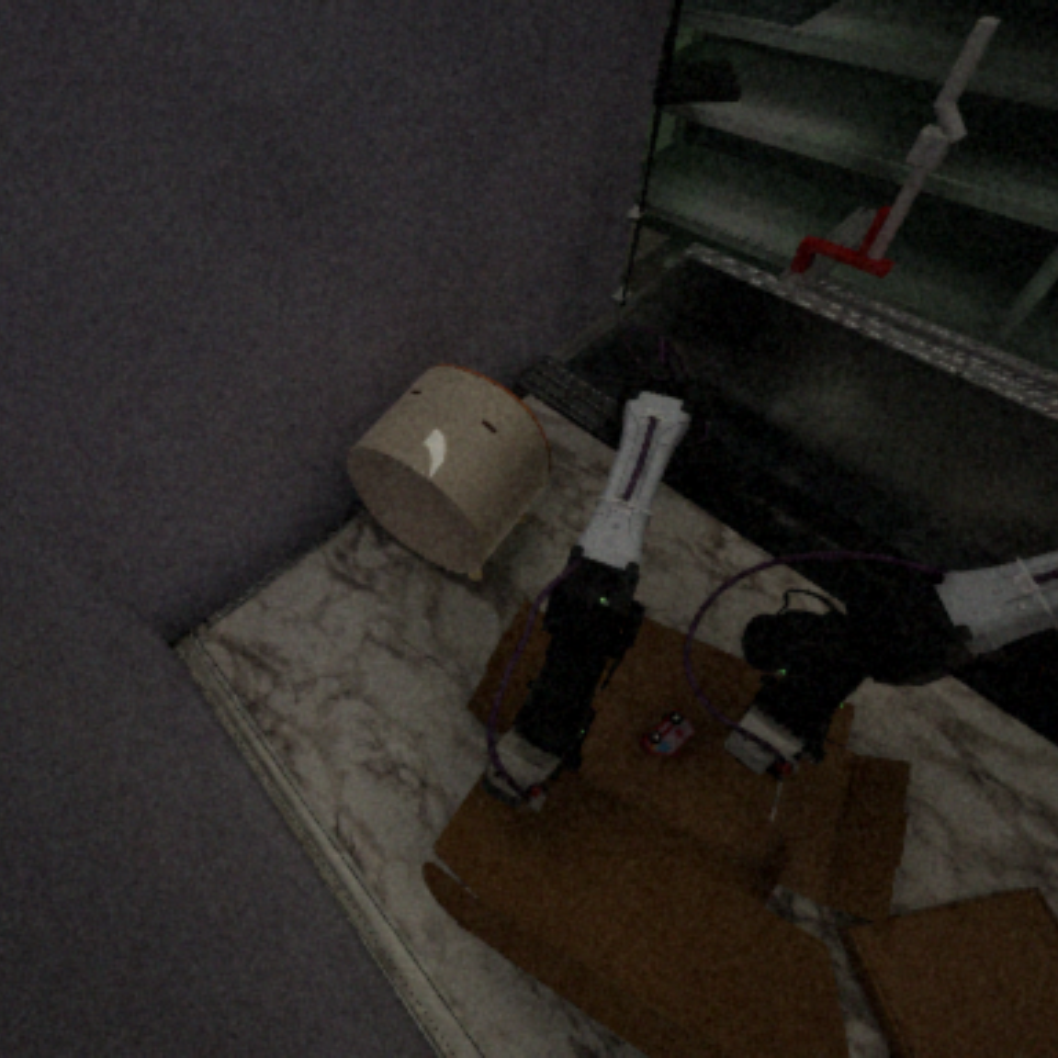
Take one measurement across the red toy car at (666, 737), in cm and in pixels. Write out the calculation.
True span ~ 6.8 cm
Opposite edges: (648, 754), (688, 719)
Apparent span = sqrt((688 - 648)**2 + (754 - 719)**2) = 53 px
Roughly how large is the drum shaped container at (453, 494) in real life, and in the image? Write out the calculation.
True span ~ 23.0 cm
Opposite edges: (391, 407), (517, 523)
Apparent span = sqrt((517 - 391)**2 + (523 - 407)**2) = 171 px
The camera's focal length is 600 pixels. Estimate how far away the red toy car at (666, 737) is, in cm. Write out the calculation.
Depth = focal length * true span / apparent span = 600 * 6.8 / 53 = 77.0 cm
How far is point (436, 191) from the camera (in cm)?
76.3
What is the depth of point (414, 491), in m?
0.756
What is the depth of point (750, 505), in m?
0.938
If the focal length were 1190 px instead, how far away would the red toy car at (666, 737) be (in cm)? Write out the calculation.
Depth = focal length * true span / apparent span = 1190 * 6.8 / 53 = 152.7 cm
